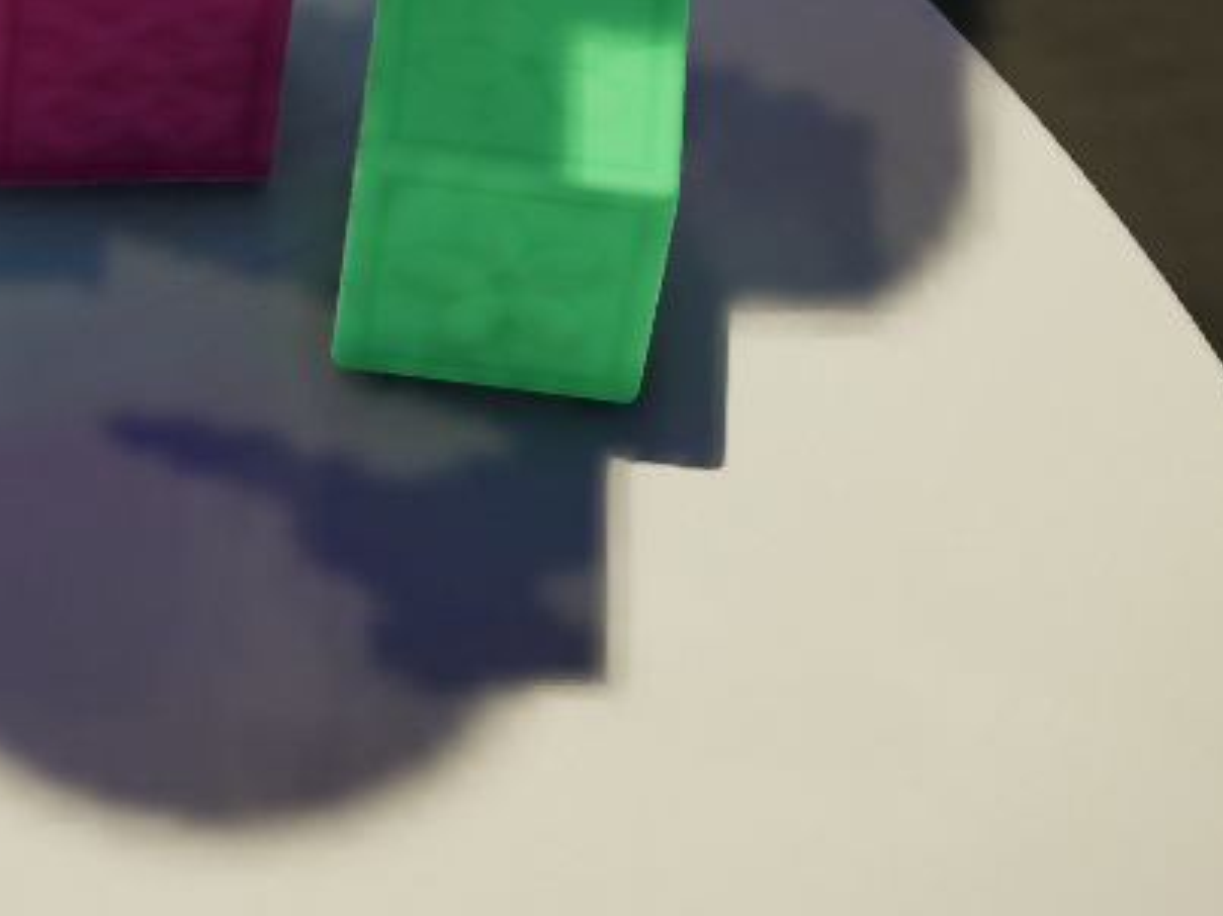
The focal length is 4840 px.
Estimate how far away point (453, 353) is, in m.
0.84
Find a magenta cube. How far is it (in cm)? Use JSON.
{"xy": [220, 71], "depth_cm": 85.2}
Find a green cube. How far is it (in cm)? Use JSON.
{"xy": [523, 98], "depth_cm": 82.1}
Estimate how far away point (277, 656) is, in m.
0.80
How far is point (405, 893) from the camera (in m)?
0.77
